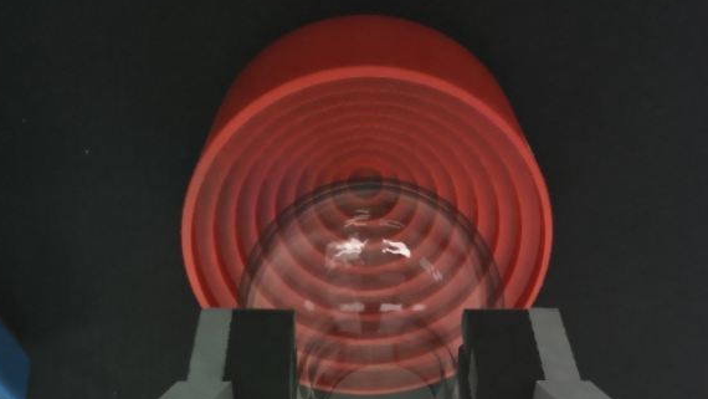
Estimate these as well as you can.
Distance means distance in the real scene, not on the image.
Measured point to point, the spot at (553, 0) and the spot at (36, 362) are 0.204 metres apart.
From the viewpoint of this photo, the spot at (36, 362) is 0.305 metres away.
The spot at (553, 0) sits 0.256 metres from the camera.
